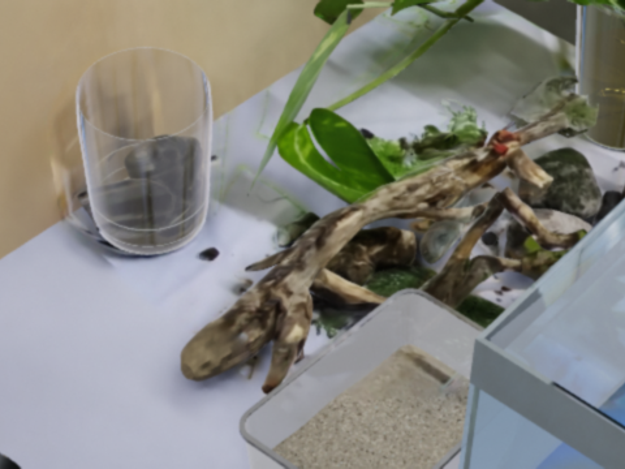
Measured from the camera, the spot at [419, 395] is 174 centimeters away.
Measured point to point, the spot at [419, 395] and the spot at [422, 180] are 18 centimeters apart.
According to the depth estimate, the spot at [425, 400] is 174 centimeters from the camera.
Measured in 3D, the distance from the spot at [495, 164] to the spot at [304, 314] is 21 centimeters.
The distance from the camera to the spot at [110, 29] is 186 centimeters.
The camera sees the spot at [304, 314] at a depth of 179 centimeters.
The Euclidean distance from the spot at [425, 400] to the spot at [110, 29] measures 38 centimeters.
